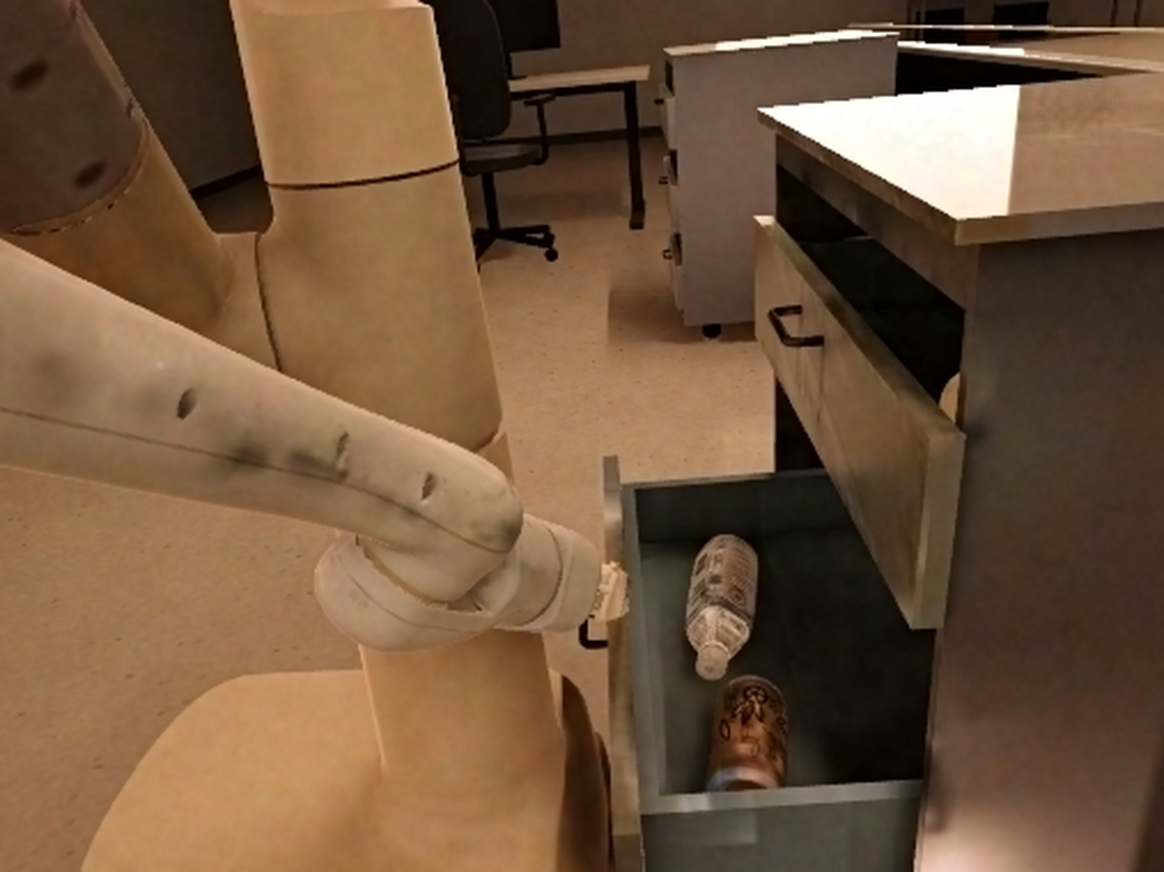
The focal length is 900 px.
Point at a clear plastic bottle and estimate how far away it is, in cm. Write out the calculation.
Location: (724, 579)
Endpoints: (688, 590), (755, 601)
Apparent size = √((755 - 688)² + (601 - 590)²) = 68 px
Real size ≈ 7.2 cm
Distance = focal length × real size / apparent size = 900 × 7.2 / 68 = 95.3 cm
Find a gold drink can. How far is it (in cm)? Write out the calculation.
Location: (754, 730)
Endpoints: (711, 733), (787, 736)
Apparent size = √((787 - 711)² + (736 - 733)²) = 76 px
Real size ≈ 6.2 cm
Distance = focal length × real size / apparent size = 900 × 6.2 / 76 = 73.4 cm
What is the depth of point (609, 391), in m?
2.63
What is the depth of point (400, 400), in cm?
67.5
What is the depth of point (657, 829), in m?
0.65
